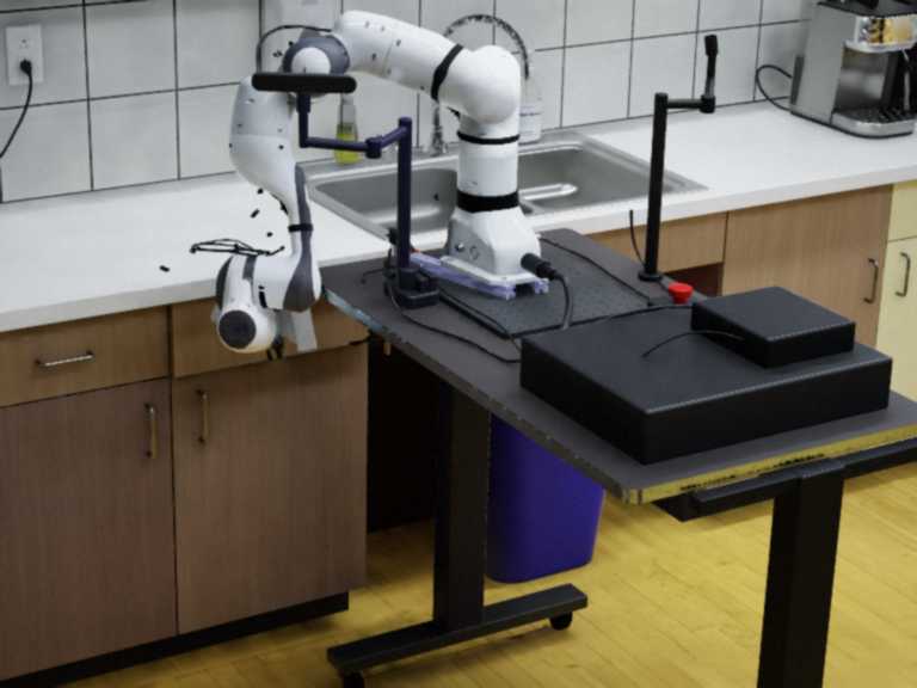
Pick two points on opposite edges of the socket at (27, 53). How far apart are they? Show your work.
Actual span: about 7.4 cm
Opposite edges: (6, 55), (41, 53)
Span in pixels = sqrt((41 - 6)^2 + (55 - 53)^2) = 35 px
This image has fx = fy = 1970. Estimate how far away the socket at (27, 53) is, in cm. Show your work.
Distance = focal length * actual span / span in pixels = 1970 * 7.4 / 35 = 416.5 cm
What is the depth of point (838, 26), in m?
4.81
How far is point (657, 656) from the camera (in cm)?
416.9
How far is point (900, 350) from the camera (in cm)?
485.8
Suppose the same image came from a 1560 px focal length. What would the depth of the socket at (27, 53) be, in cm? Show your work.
Distance = focal length * actual span / span in pixels = 1560 * 7.4 / 35 = 329.8 cm
